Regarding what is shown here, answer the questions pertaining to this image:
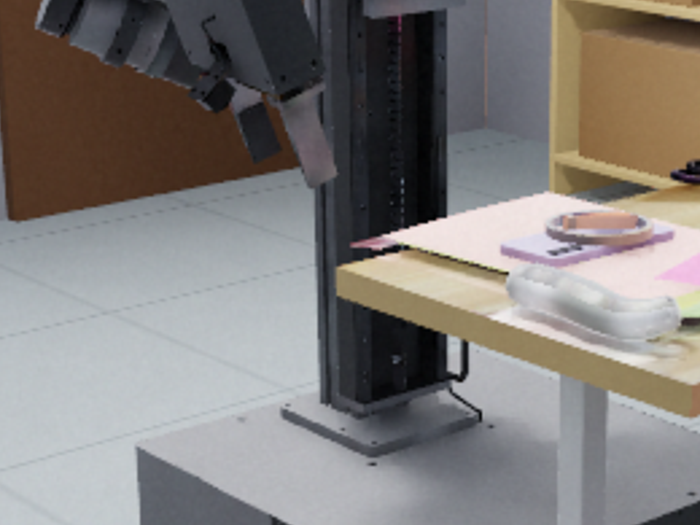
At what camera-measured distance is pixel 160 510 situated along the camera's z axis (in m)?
2.353

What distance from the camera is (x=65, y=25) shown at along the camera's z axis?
1618 millimetres

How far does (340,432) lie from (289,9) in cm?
100.7

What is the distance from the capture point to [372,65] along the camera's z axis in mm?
2282

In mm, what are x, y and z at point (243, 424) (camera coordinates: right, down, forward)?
(-131, 200, 2431)

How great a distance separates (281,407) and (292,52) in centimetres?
106.3

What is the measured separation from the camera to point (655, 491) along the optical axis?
2196 millimetres

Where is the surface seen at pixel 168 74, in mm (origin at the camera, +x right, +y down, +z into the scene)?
(-150, -156, 1650)

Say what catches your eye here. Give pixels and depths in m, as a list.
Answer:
- light purple phone (580, 254): 1.577 m

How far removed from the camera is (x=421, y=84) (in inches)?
91.33

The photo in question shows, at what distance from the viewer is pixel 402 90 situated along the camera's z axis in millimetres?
2317

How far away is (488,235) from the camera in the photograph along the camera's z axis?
1.663 metres

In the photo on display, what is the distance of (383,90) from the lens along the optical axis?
2.299 m
